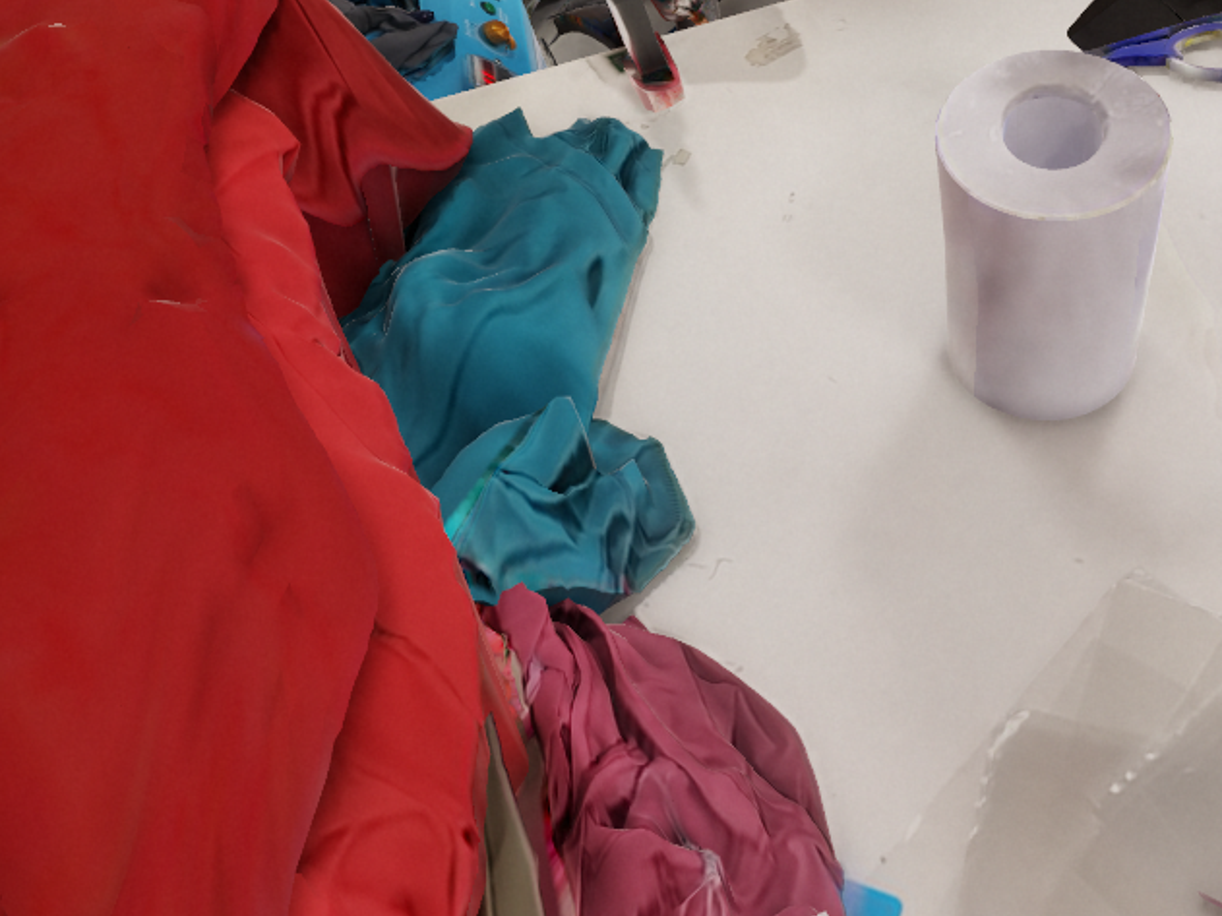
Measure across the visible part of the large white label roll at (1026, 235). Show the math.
Real size ≈ 8.8 cm
Opposite edges: (943, 235), (1158, 235)
Apparent size = 1158 - 943 = 215 px
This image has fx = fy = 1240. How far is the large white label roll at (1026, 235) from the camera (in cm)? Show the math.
Depth = focal length · real size / apparent size = 1240 · 8.8 / 215 = 50.8 cm
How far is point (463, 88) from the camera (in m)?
1.169
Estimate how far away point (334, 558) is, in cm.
39.0
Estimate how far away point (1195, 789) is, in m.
0.496
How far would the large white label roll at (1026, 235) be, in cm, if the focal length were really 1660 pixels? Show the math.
Depth = focal length · real size / apparent size = 1660 · 8.8 / 215 = 67.9 cm
